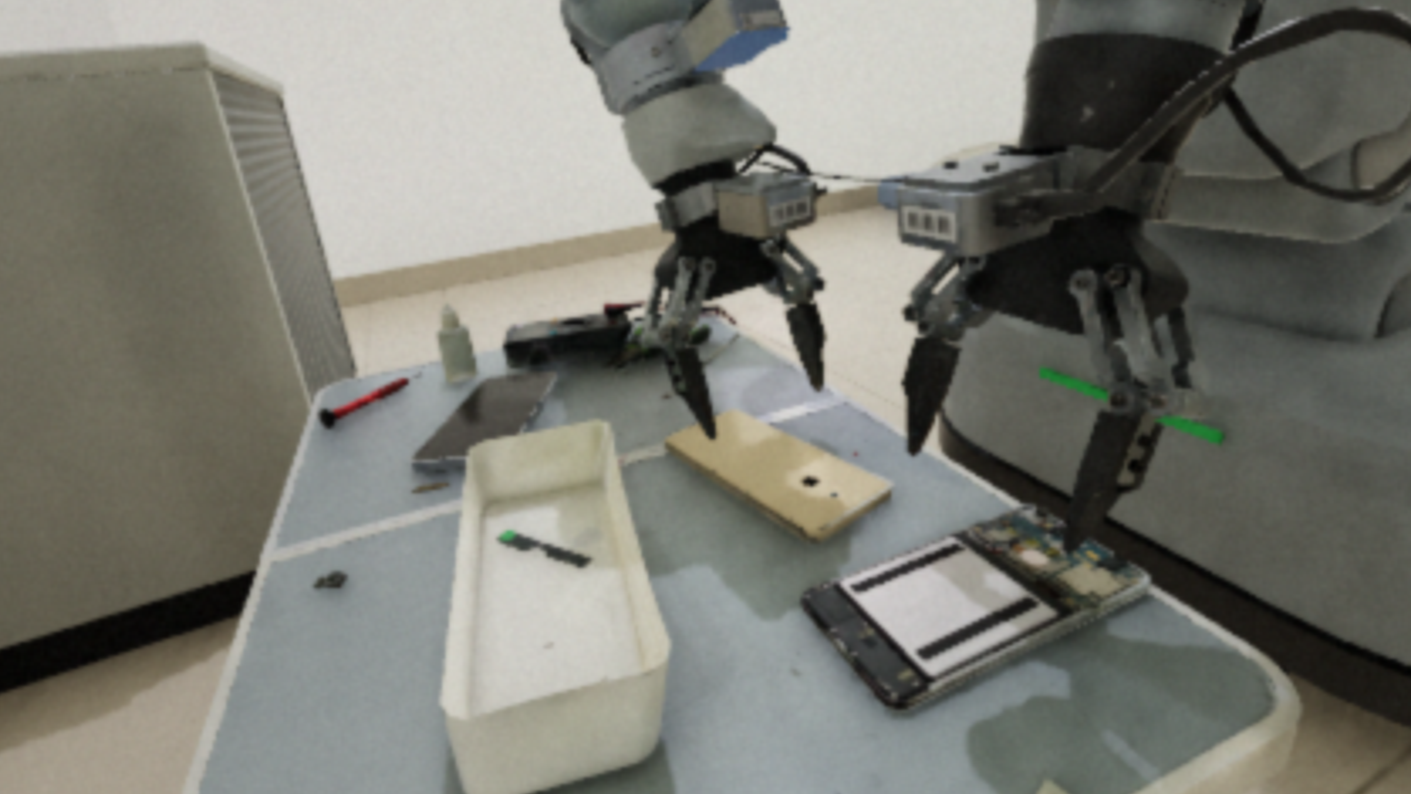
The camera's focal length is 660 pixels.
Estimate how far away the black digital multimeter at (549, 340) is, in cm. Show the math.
Real size ≈ 13.1 cm
Opposite edges: (503, 348), (634, 326)
Size in pixels = √((634 - 503)² + (348 - 326)²) = 133 px
Depth = focal length · real size / size in pixels = 660 · 13.1 / 133 = 65.0 cm
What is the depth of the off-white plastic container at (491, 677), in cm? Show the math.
Real size ≈ 8.9 cm
Opposite edges: (449, 632), (650, 582)
Size in pixels = √((650 - 449)² + (632 - 582)²) = 207 px
Depth = focal length · real size / size in pixels = 660 · 8.9 / 207 = 28.4 cm
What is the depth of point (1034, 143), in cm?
26.7
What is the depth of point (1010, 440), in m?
0.696
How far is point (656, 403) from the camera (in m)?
0.555
